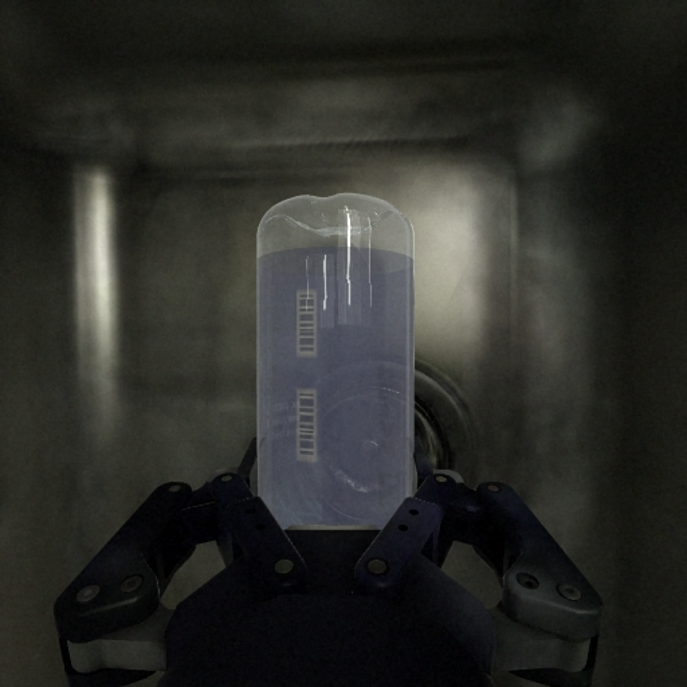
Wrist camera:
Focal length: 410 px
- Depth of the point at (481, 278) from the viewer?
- 8.9 in
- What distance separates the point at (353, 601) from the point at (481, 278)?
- 7.4 in
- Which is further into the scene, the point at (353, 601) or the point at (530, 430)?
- the point at (530, 430)
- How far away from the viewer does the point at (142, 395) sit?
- 9.1 in
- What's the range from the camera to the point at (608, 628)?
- 7.8 in
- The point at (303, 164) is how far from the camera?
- 8.9 in
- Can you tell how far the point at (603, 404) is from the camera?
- 7.8 in
